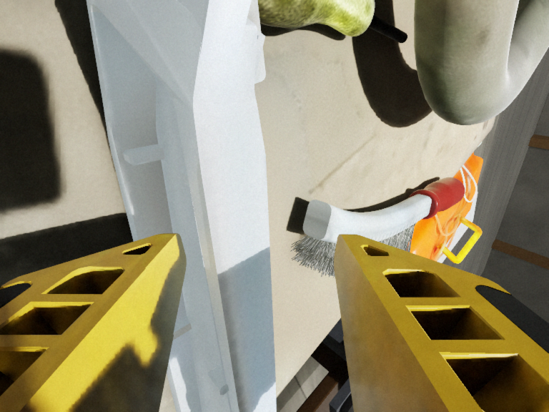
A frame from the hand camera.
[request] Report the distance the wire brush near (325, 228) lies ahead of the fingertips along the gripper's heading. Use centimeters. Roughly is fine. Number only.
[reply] 6
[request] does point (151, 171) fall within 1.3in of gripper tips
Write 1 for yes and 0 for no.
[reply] 0
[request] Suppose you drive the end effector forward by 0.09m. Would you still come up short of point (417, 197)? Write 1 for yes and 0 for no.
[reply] 1
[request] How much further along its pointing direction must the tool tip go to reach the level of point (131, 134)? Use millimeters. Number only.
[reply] 30
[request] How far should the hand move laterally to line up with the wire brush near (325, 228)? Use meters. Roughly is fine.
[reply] right: 0.03
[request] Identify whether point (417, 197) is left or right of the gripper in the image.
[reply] right
